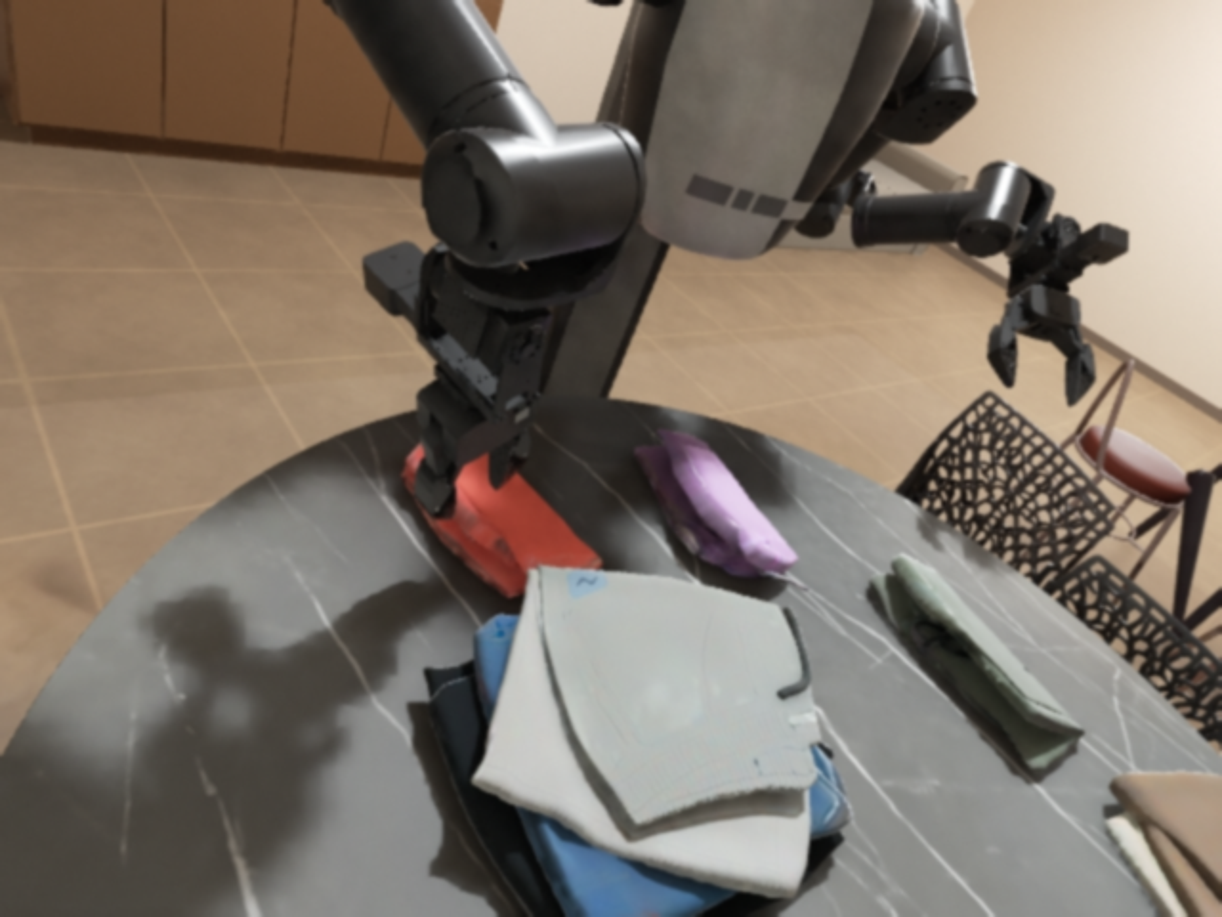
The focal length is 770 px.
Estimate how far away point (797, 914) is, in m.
0.61
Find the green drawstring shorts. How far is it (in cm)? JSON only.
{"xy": [1005, 688], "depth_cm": 82.7}
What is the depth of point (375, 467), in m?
0.84
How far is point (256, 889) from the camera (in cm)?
49.6
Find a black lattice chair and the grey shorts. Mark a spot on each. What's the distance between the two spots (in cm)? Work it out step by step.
Black lattice chair: at (923, 463), depth ≈ 172.0 cm
Grey shorts: at (661, 719), depth ≈ 61.1 cm
Gap across the image ≈ 68.2 cm
Depth gap = 172.0 − 61.1 = 110.9 cm
Straight-line distance = √(gap across the image² + depth gap²) = √(68.2² + 110.9²) = 130.2 cm
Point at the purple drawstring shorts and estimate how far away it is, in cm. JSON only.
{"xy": [711, 509], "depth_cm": 87.8}
